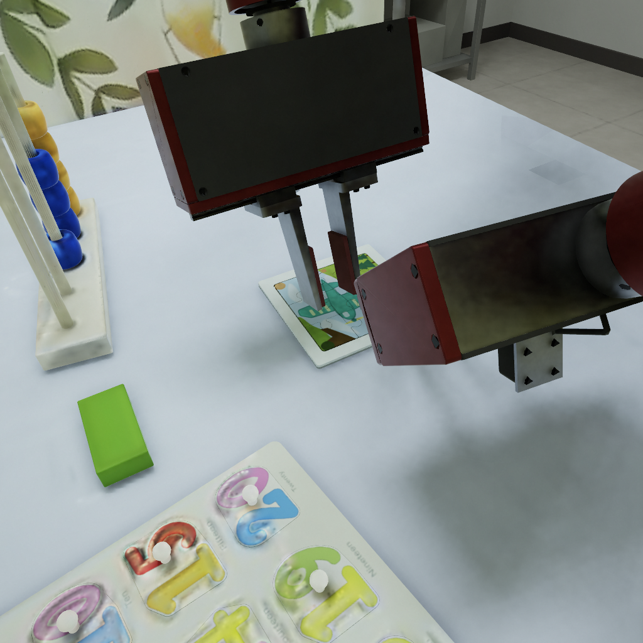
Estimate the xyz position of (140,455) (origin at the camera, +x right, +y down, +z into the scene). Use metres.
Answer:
(-0.103, 0.076, 0.308)

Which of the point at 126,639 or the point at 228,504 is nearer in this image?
the point at 126,639

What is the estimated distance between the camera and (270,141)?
0.302m

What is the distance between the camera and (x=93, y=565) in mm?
271

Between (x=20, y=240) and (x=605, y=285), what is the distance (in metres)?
0.326

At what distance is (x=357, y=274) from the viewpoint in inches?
14.26

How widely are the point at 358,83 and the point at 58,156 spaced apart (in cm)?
29.3

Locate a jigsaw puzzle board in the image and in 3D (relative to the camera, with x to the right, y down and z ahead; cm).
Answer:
(295, 325), at (-1.9, 0.3, 39.8)

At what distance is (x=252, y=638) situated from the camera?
0.243m

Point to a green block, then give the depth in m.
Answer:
(117, 453), 0.309 m

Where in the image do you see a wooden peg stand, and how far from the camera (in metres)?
(63, 304), 0.378 metres

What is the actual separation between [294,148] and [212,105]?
5.1 centimetres

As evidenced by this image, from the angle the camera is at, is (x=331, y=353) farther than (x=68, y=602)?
Yes

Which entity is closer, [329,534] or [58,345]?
[329,534]

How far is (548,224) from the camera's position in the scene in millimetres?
197

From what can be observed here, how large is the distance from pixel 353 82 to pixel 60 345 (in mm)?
260

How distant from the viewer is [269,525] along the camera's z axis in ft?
0.927

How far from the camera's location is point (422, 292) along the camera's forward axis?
187mm

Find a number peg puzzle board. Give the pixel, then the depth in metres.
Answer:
(319,520), 0.284 metres

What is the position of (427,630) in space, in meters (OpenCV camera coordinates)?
(0.048, 0.139, 0.243)

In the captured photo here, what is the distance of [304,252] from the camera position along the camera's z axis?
1.118 feet
